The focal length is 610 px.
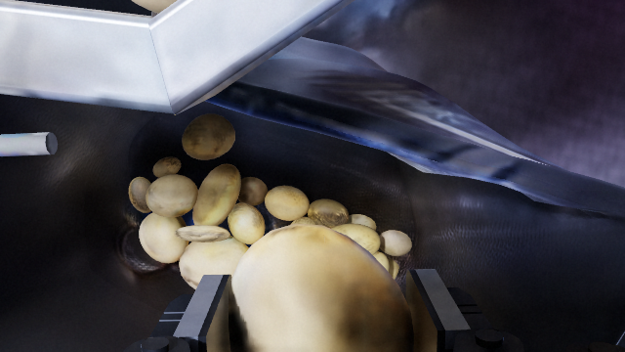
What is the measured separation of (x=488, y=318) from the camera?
1.371 feet

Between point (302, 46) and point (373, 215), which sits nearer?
point (373, 215)

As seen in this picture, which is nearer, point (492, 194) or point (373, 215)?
point (492, 194)

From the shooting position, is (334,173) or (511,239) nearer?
(511,239)

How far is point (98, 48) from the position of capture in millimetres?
175

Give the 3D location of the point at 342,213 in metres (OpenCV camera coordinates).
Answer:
(0.027, 0.034, 0.546)

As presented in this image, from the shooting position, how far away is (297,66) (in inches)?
14.52

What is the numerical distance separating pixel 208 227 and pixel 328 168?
120mm

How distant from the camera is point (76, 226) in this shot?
50.9 centimetres

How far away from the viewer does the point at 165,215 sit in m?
0.546

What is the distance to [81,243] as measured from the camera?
518 millimetres

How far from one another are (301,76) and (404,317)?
0.234 m

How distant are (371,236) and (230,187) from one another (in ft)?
0.431

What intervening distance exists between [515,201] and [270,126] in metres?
0.228

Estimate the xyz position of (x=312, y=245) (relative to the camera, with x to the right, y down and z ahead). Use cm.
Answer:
(0.0, 1.6, 13.9)

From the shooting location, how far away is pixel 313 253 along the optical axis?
0.137 meters

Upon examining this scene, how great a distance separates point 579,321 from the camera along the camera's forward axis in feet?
1.071
